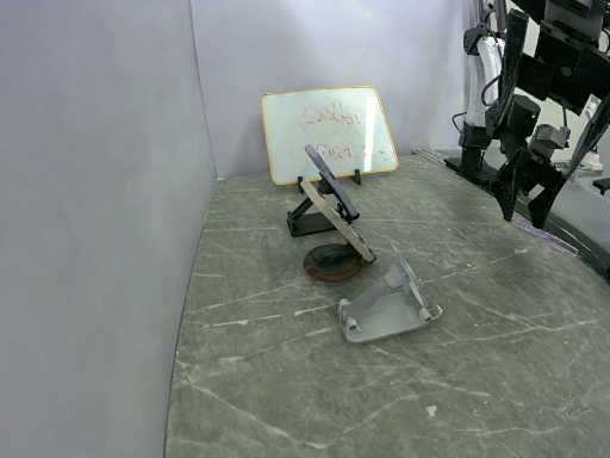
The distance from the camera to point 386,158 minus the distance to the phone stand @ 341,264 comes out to 12.1 inches.
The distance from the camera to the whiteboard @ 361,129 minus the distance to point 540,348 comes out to 19.5 inches.
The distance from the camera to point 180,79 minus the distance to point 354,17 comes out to -7.7 inches.
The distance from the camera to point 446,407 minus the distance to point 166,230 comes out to -6.8 inches.
